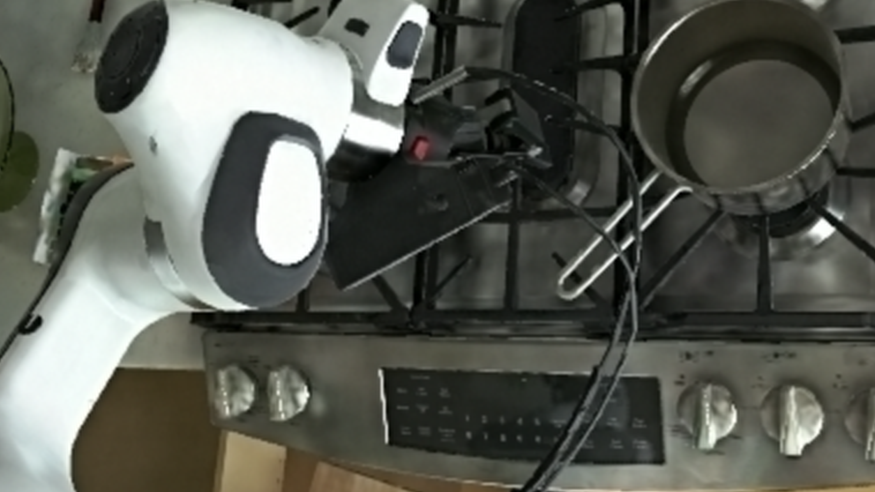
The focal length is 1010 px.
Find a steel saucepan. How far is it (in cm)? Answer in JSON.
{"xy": [746, 72], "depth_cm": 90.4}
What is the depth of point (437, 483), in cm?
198.5
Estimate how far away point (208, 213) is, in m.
0.544
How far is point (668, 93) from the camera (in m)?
0.903
